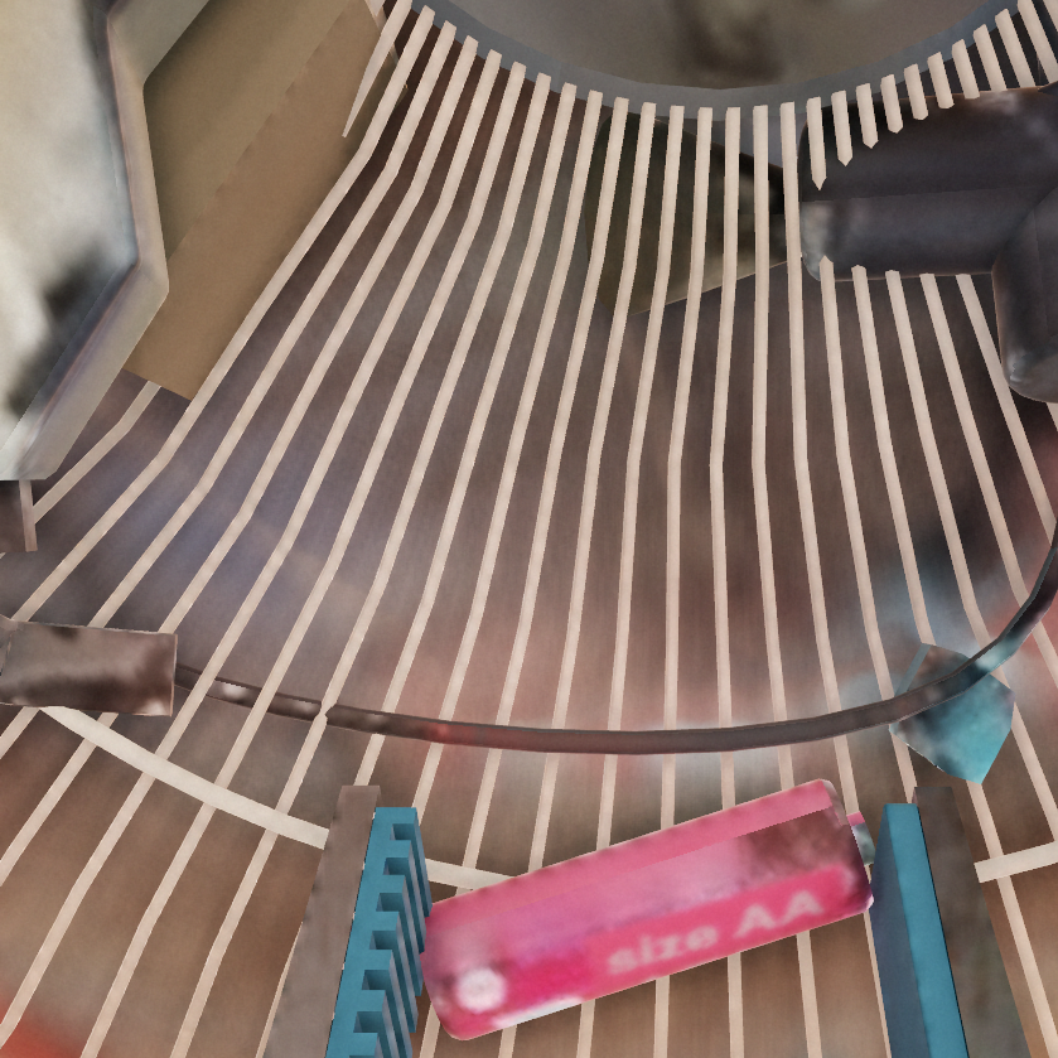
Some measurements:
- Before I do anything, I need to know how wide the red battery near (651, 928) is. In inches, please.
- My estimate is 0.5in.
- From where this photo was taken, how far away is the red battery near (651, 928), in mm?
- It's about 131mm away.
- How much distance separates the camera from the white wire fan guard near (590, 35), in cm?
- Looks like 13.0cm.
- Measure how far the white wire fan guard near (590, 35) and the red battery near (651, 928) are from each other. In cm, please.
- Roughly 8.7cm in a straight line.
